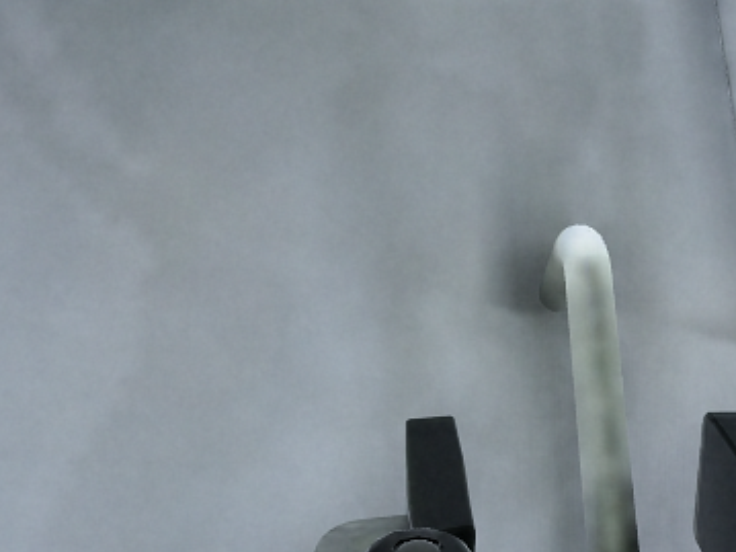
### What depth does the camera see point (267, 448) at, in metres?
That's 0.196m.

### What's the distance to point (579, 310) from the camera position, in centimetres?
Somewhere near 17.8cm.

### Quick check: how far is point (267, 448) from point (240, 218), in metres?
It's about 0.046m.

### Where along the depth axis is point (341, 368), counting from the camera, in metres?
0.203m.

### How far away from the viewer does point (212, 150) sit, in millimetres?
Maybe 224mm.

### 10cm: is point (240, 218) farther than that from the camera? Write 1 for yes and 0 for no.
1

